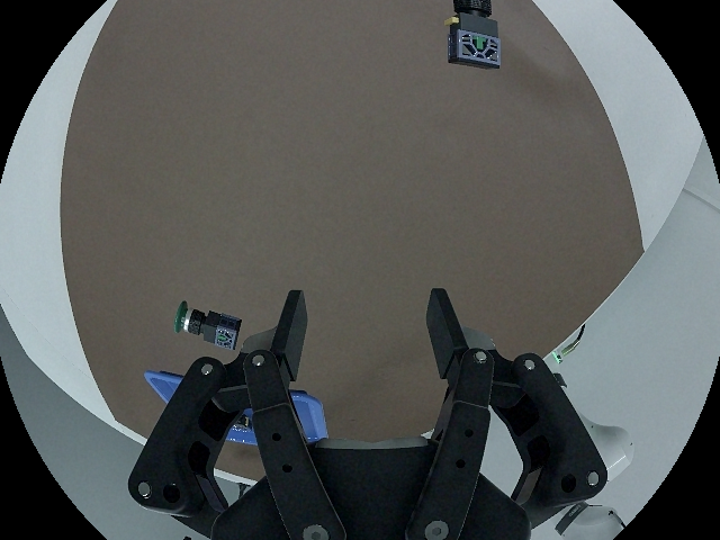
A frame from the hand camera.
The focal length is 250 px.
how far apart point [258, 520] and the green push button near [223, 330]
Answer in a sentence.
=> The vector from point [258, 520] to the green push button near [223, 330] has a length of 247 mm.
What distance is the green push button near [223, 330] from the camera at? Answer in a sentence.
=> The z-distance from the camera to the green push button near [223, 330] is 248 mm.
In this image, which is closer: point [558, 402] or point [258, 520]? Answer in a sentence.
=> Of point [558, 402] and point [258, 520], nearest the camera position is point [258, 520].
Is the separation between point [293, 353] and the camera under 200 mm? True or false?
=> True.
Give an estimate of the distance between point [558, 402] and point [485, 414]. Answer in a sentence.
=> The segment joining point [558, 402] and point [485, 414] has a length of 30 mm.
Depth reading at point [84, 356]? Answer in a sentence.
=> Point [84, 356] lies at roughly 348 mm from the camera.
